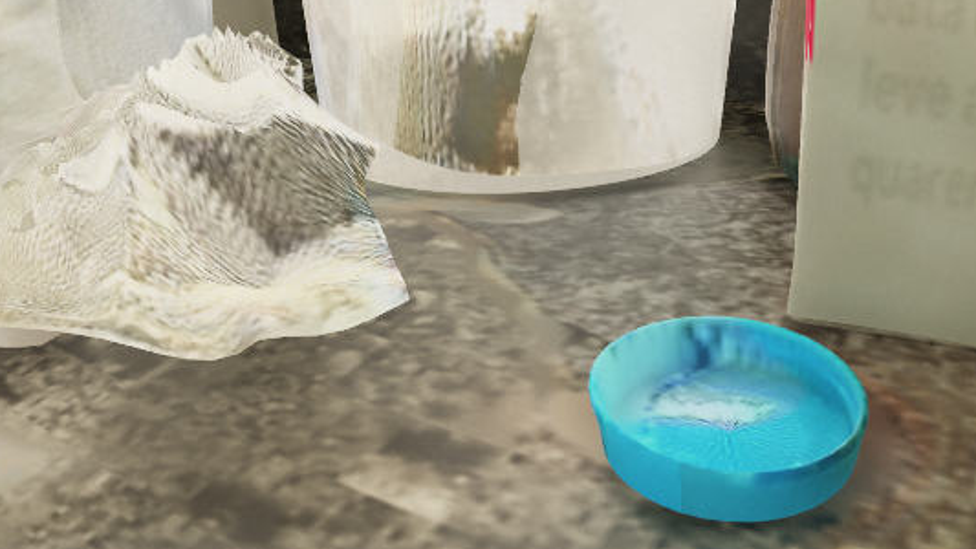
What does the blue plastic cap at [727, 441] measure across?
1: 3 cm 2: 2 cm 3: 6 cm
3: 6 cm
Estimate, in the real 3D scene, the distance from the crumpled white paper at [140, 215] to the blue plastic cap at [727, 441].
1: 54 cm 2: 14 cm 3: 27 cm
2: 14 cm
